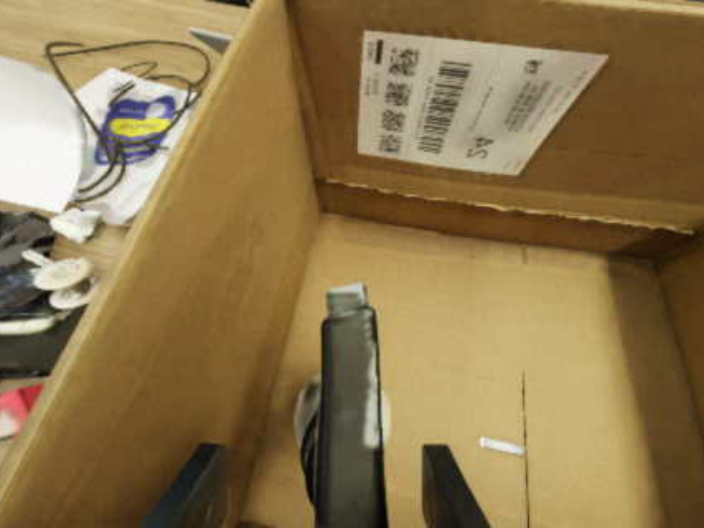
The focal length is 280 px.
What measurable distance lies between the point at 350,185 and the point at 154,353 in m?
0.253

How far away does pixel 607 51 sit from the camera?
0.570 ft

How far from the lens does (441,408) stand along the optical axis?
0.997 feet

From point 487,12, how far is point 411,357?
298mm

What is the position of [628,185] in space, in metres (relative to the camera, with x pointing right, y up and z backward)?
(0.257, 0.073, -0.267)

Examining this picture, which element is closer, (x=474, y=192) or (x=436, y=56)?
(x=436, y=56)

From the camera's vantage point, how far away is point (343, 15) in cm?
17.6

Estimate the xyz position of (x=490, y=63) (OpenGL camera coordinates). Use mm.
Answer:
(91, 132, -187)

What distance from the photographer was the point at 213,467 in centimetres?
7.0

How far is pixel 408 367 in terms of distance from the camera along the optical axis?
318 mm

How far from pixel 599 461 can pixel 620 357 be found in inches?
4.62

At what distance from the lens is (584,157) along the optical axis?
0.243 m

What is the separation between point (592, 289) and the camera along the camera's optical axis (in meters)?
0.363

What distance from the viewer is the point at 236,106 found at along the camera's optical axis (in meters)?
0.142

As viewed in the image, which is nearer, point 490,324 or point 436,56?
point 436,56

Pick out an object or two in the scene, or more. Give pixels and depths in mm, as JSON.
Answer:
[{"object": "small white strip", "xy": [515, 447], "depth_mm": 292}, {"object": "dark cable", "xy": [48, 50], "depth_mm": 331}, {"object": "spool", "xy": [79, 289], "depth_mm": 327}]

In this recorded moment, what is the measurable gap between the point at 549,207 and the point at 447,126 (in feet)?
0.519

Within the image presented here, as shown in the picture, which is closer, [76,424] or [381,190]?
[76,424]
